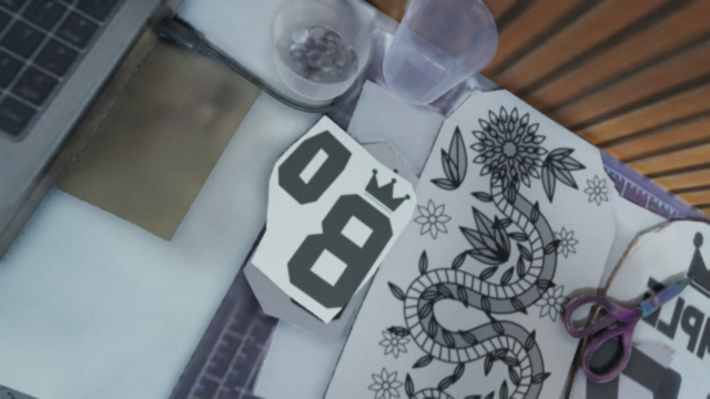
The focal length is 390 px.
Distance, the spot at (586, 172) to the brown envelope at (124, 180)? -> approximately 32.1 centimetres
Guess how far the spot at (213, 384) is from the lens. -> approximately 22.5 centimetres
please estimate depth for the brown envelope at (124, 180) -> approximately 22.6 centimetres
How far away does the small number transfer paper at (316, 255) sit from the point where this was shot? -> approximately 24.2 centimetres
Work out how far the translucent cup at (414, 53) is from the camera's viewpoint. -> approximately 22.4 centimetres
